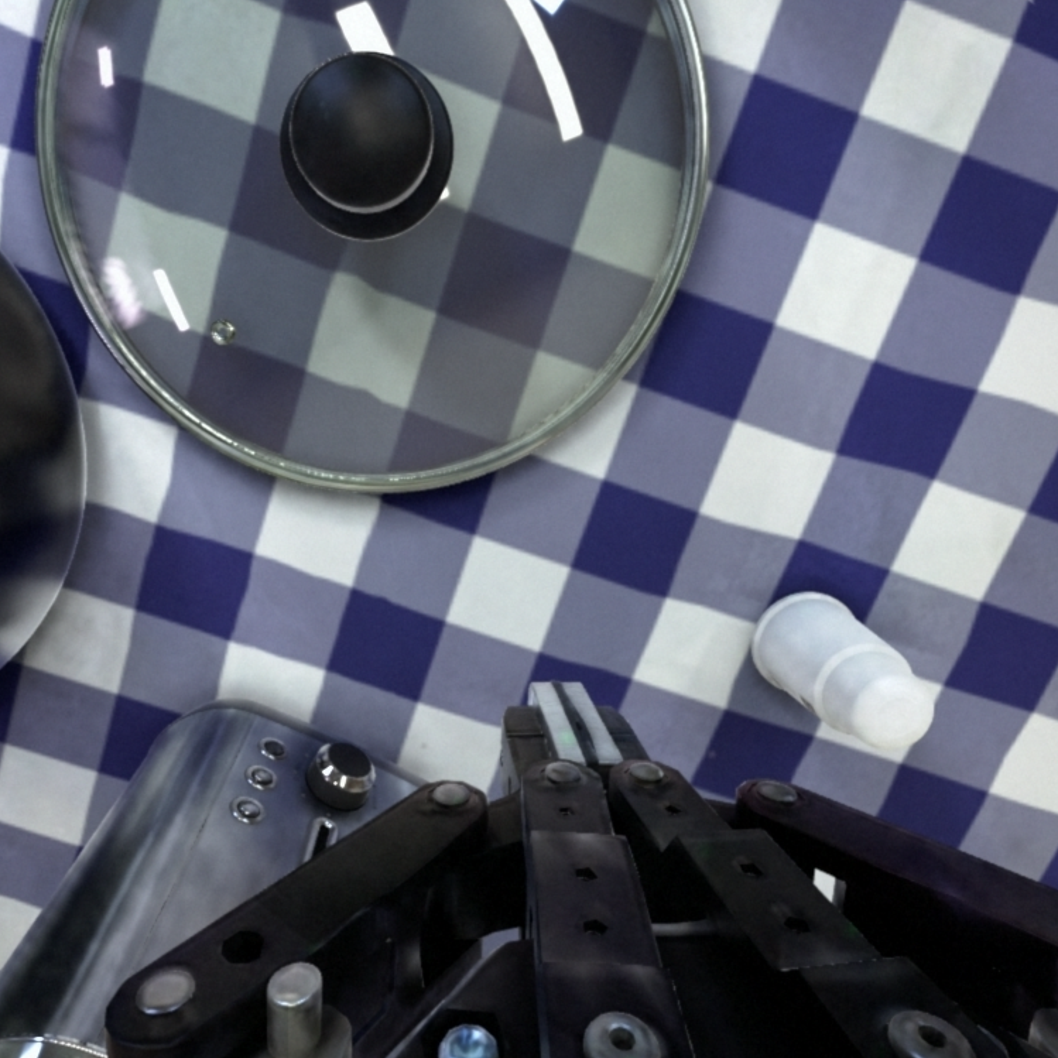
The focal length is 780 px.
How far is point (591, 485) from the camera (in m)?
0.32
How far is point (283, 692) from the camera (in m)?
0.35
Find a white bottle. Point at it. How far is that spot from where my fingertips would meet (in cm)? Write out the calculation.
Where the fingertips would meet: pixel (551, 723), depth ~ 16.8 cm
White bottle: pixel (838, 668), depth ~ 28.4 cm
Forward = object depth - fingertip depth = 28.4 - 16.8 = 11.6 cm
Right of the fingertips ~ 12.3 cm
Down from the fingertips ~ 1.0 cm
Straight-line distance = sqrt(forward**2 + right**2 + down**2) = sqrt(11.6**2 + 12.3**2 + 1.0**2) = 16.9 cm
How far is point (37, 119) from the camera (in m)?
0.28
